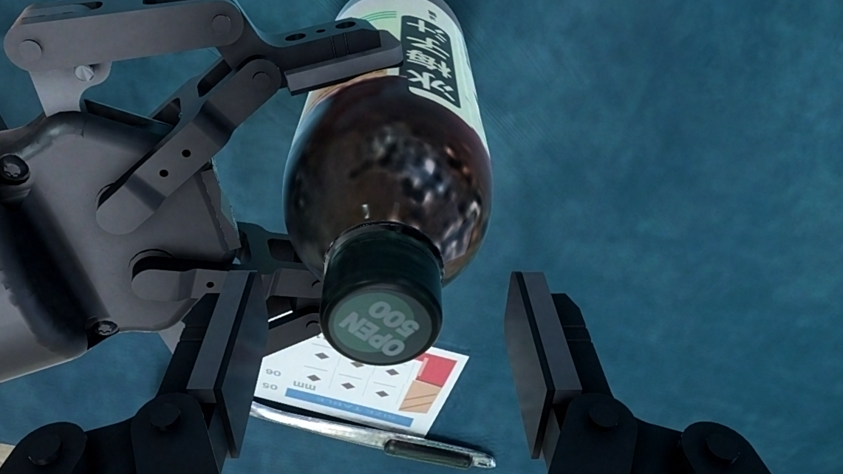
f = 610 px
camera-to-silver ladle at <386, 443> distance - 46.5 cm
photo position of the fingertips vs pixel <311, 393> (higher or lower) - higher
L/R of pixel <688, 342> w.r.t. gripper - right
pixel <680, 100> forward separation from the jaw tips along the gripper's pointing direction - 18.3 cm
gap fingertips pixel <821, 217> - 32.6 cm
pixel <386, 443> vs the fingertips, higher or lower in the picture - lower
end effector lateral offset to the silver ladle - left 0.3 cm
